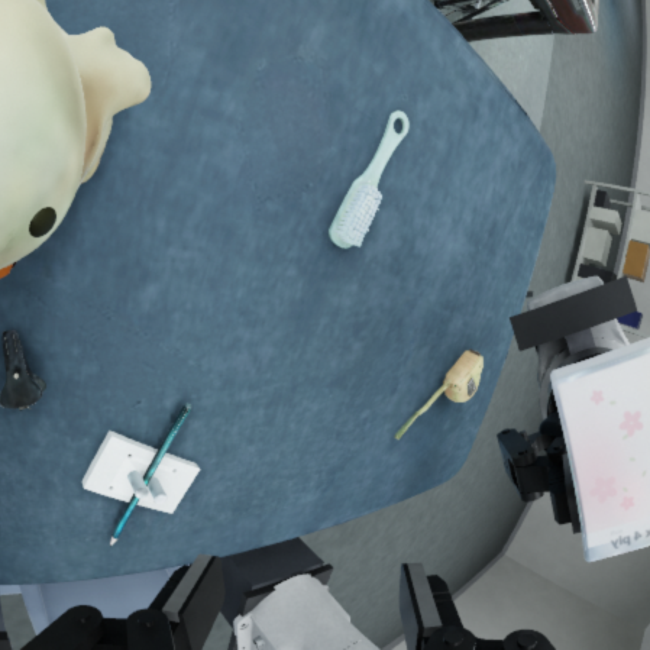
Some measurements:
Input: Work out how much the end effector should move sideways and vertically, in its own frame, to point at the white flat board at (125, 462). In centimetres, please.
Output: You'd move 17.7 centimetres left and 3.0 centimetres down.
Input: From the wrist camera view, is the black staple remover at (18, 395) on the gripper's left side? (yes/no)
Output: Yes
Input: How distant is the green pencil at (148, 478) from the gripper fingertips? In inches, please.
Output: The green pencil at (148, 478) is 9.9 inches away.
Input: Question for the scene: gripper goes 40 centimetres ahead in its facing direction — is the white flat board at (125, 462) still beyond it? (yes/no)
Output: No
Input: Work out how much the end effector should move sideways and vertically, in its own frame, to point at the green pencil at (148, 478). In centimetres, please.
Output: You'd move 16.2 centimetres left and 4.7 centimetres down.
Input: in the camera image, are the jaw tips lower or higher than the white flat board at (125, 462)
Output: In the camera image, the jaw tips appear lower than the white flat board at (125, 462).
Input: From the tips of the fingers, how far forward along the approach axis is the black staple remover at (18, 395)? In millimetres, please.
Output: Around 81 millimetres to go.
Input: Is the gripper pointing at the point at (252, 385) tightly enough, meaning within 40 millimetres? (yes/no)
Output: No
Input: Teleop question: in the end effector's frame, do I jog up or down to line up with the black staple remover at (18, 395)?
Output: It's up.
